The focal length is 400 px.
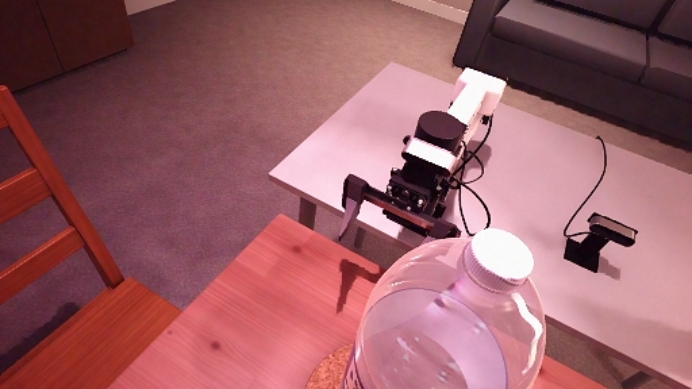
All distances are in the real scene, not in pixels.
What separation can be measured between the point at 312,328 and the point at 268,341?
6.8 cm

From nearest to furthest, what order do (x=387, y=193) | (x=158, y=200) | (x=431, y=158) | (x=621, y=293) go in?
1. (x=431, y=158)
2. (x=387, y=193)
3. (x=621, y=293)
4. (x=158, y=200)

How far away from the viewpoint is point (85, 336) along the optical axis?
0.838m

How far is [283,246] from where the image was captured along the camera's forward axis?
2.303 feet

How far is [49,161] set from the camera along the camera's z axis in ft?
2.391

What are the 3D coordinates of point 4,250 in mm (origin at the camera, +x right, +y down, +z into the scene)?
(-1228, 202, 1433)

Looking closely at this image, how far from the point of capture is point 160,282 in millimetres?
1428

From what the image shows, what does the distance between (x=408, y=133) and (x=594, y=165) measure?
0.448 metres

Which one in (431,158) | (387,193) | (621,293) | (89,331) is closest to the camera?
(431,158)

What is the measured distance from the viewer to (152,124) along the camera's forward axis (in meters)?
2.041

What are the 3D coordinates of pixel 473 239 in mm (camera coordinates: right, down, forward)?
(88, 31, 274)

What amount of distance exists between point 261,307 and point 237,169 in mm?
1370

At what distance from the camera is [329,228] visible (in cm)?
171.5

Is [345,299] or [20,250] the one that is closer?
[345,299]

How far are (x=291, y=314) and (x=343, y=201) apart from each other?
7.81 inches

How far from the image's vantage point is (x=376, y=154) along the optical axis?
0.882 metres

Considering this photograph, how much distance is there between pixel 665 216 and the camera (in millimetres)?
854

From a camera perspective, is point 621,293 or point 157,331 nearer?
point 621,293

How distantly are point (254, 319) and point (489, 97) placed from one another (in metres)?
0.561

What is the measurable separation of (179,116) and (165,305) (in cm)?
146.1

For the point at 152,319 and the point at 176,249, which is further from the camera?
the point at 176,249

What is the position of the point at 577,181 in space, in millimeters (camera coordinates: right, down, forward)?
(524, -29, 900)

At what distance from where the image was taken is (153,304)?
35.76 inches
